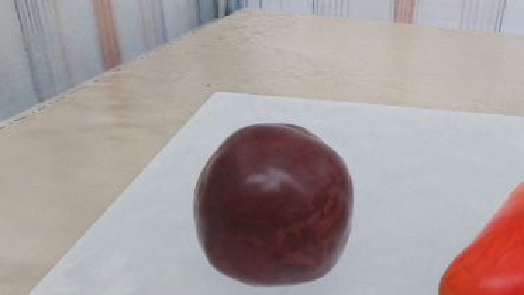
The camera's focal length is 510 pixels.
narrower than 4 centimeters, the dark brown round fruit at (279, 220)?
A: No
B: Yes
Answer:
A
